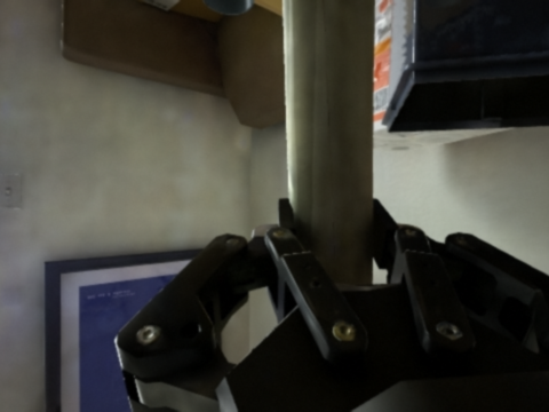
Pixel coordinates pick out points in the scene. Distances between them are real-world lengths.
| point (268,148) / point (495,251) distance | 134.5 centimetres. |
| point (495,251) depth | 11.1 centimetres. |
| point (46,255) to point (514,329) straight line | 130.0 centimetres. |
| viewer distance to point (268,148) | 142.2 centimetres. |
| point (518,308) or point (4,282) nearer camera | Point (518,308). |
